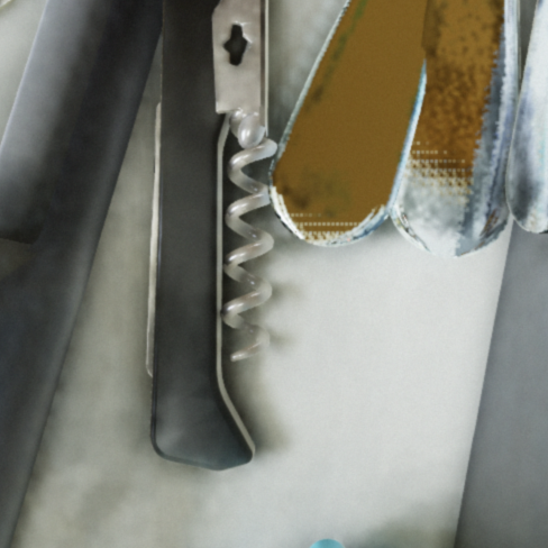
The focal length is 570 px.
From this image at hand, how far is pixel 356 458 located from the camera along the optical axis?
115 mm

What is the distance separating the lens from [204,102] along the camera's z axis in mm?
111

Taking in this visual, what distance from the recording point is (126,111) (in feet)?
0.399

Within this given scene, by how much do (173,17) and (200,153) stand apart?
28mm

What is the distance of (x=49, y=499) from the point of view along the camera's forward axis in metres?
0.120

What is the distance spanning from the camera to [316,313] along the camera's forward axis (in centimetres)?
11.6

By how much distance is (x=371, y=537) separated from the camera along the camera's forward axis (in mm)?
114

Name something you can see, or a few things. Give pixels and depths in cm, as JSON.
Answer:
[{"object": "spoon", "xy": [374, 72], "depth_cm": 11.2}]

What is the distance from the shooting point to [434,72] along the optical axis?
0.112 metres

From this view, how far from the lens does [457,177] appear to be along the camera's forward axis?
11.3 centimetres

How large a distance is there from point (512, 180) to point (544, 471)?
2.10 inches

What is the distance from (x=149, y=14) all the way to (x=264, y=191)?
4.8 centimetres

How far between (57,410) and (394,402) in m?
0.068

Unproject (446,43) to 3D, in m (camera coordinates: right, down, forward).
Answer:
(0.035, -0.048, 0.111)

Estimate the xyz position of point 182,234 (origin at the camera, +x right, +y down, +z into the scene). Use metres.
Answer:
(-0.017, -0.008, 0.111)
